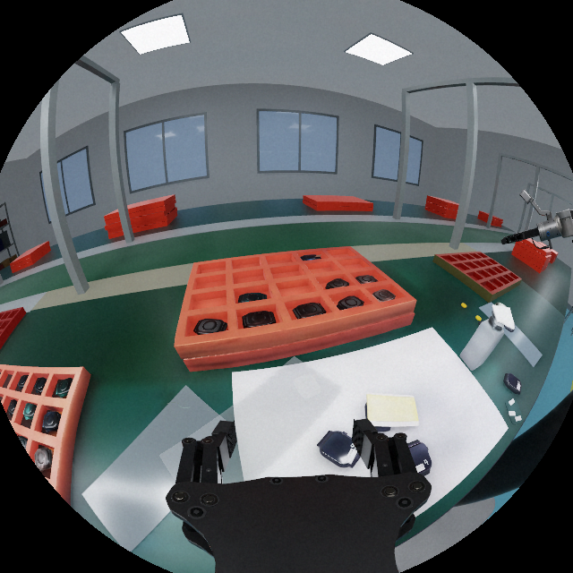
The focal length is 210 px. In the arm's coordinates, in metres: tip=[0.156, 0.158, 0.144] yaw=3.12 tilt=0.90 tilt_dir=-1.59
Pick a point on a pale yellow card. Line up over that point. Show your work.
Pale yellow card: at (394, 405)
Spot straight below the gripper: (290, 467)
Error right in the image ≈ 0.149 m
Error up in the image ≈ 0.069 m
Image right, in the arm's axes = (cos(yaw), sin(yaw)) = (cos(3.12), sin(3.12)) = (-1.000, 0.022)
Image up, in the arm's axes = (-sin(yaw), cos(yaw)) = (-0.022, -1.000)
Move = error right · image right + error up · image up = 0.149 · (-1.000, 0.022) + 0.069 · (-0.022, -1.000) = (-0.151, -0.066) m
Target = tip + move = (0.156, 0.158) + (-0.151, -0.066) = (0.005, 0.092) m
Length of the move = √((-0.151)² + (-0.066)²) = 0.165 m
Lined up before the move (within 0.02 m)? 0.165 ≥ 0.02, so no
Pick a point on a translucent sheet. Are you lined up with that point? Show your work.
Translucent sheet: at (148, 480)
Spot straight below the gripper: (290, 467)
Error right in the image ≈ -0.182 m
Error up in the image ≈ -0.055 m
Image right, in the arm's axes = (cos(yaw), sin(yaw)) = (cos(3.12), sin(3.12)) = (-1.000, 0.022)
Image up, in the arm's axes = (-sin(yaw), cos(yaw)) = (-0.022, -1.000)
Move = error right · image right + error up · image up = -0.182 · (-1.000, 0.022) + (-0.055) · (-0.022, -1.000) = (0.183, 0.051) m
Target = tip + move = (0.156, 0.158) + (0.183, 0.051) = (0.339, 0.209) m
Length of the move = √(0.183² + 0.051²) = 0.190 m
Lined up (within 0.02 m)? 0.190 ≥ 0.02, so no
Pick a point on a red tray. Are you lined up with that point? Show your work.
Red tray: at (76, 389)
Spot straight below the gripper: (290, 467)
Error right in the image ≈ -0.375 m
Error up in the image ≈ 0.033 m
Image right, in the arm's axes = (cos(yaw), sin(yaw)) = (cos(3.12), sin(3.12)) = (-1.000, 0.022)
Image up, in the arm's axes = (-sin(yaw), cos(yaw)) = (-0.022, -1.000)
Move = error right · image right + error up · image up = -0.375 · (-1.000, 0.022) + 0.033 · (-0.022, -1.000) = (0.374, -0.041) m
Target = tip + move = (0.156, 0.158) + (0.374, -0.041) = (0.530, 0.117) m
Length of the move = √(0.374² + (-0.041)²) = 0.376 m
Lined up (within 0.02 m)? 0.376 ≥ 0.02, so no
